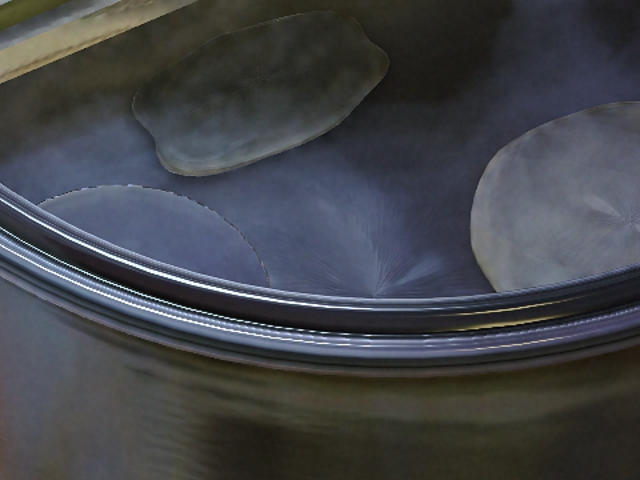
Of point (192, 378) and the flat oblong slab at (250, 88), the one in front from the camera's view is point (192, 378).
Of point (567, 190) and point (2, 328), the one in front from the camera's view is point (2, 328).
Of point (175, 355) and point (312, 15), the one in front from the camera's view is point (175, 355).
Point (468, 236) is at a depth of 1.52 metres.
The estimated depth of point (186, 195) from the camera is 1.54 metres.
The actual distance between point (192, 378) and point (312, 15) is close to 0.51 metres.
